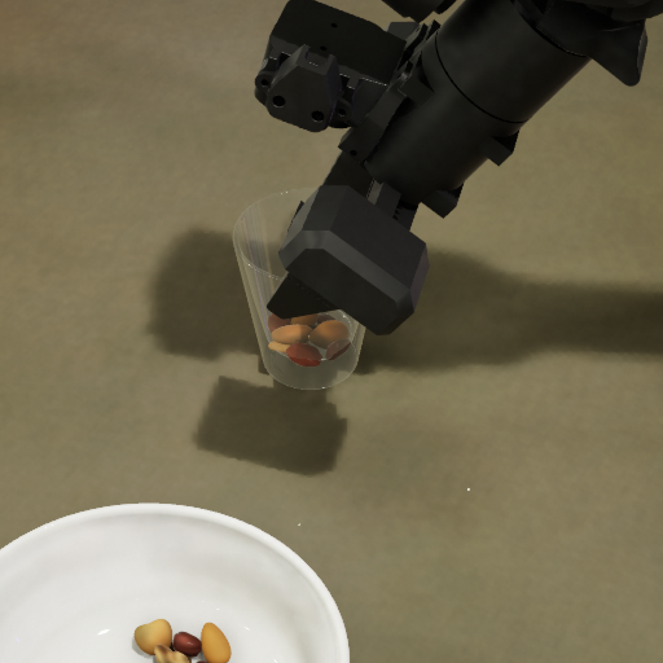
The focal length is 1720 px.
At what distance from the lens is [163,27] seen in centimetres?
115.6

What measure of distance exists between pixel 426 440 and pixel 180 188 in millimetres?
251

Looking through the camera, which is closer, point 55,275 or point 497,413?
point 497,413

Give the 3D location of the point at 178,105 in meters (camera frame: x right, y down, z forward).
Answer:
(-0.097, -0.143, 1.087)

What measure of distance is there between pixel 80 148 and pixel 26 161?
34 millimetres

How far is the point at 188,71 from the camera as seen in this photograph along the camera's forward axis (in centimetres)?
111.6

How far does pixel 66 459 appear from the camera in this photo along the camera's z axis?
0.852 meters

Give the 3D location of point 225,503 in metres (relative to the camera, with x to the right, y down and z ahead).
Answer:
(-0.051, 0.083, 0.831)

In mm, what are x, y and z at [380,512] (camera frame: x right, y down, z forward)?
(23, 87, 827)

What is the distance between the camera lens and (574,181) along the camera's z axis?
103.1 centimetres

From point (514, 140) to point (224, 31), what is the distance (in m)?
0.435

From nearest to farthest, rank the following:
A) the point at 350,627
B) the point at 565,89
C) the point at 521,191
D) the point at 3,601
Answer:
the point at 3,601 < the point at 350,627 < the point at 521,191 < the point at 565,89

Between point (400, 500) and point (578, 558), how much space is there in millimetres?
90

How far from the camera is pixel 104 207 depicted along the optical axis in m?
1.006

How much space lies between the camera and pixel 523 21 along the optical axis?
71.0 cm

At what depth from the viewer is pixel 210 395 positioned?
2.912 feet

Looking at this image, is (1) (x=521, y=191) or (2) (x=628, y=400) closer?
(2) (x=628, y=400)

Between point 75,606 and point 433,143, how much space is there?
10.04 inches

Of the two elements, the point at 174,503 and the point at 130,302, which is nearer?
the point at 174,503

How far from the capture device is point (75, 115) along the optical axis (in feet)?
3.533

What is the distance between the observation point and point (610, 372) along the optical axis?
0.904 metres

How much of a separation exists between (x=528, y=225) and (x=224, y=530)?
346mm

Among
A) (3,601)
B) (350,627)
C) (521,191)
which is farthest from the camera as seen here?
(521,191)
